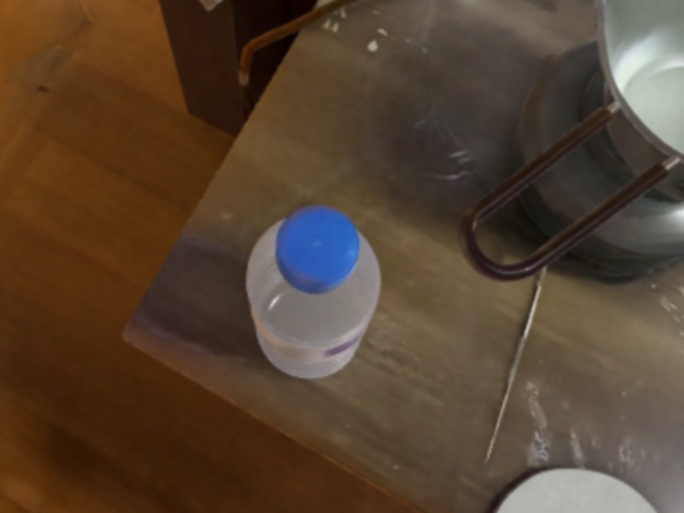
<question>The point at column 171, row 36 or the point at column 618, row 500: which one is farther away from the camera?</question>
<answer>The point at column 171, row 36, I'd say.</answer>
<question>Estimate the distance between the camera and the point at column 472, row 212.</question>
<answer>It's roughly 330 mm from the lens.</answer>
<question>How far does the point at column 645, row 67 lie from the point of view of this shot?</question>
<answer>Depth: 434 mm.</answer>
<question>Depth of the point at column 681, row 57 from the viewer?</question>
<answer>It's about 437 mm away.</answer>
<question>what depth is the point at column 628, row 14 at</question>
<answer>The point at column 628, row 14 sits about 406 mm away.</answer>
